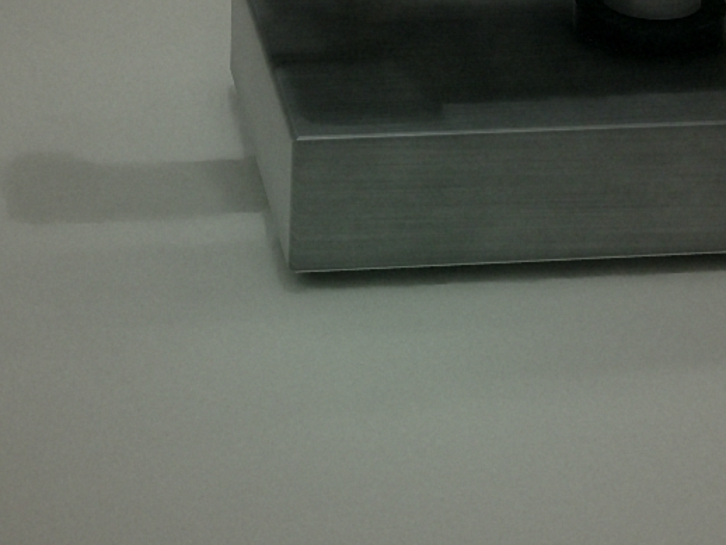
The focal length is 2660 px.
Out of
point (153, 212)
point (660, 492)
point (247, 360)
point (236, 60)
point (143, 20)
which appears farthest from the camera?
point (143, 20)

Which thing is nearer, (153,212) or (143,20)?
(153,212)

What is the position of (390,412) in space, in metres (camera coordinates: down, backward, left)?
(0.022, -0.418, -0.004)

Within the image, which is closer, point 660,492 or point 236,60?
point 660,492

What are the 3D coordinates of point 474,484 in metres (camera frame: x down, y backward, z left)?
(0.032, -0.401, -0.017)

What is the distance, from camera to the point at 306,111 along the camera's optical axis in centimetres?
44.9

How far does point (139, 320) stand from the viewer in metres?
0.441

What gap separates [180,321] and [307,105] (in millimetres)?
43

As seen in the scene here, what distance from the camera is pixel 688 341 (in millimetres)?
441

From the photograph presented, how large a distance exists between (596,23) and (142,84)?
0.097 m

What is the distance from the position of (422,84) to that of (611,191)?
1.49 inches

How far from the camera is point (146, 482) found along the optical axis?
398 millimetres

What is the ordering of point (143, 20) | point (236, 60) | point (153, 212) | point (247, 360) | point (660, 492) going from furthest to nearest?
point (143, 20) → point (236, 60) → point (153, 212) → point (247, 360) → point (660, 492)

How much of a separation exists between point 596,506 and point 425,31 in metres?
0.118

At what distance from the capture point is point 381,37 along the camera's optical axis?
0.478m

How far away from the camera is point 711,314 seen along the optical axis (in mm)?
450

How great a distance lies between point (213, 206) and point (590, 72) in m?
0.072

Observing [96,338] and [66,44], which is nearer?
[96,338]

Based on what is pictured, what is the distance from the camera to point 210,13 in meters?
0.555

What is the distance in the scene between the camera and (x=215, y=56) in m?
0.536

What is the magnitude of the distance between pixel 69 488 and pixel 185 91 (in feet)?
0.466

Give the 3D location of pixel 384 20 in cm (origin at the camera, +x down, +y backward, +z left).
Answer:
(-4.6, -48.5, -0.4)

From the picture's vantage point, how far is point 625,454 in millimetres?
410
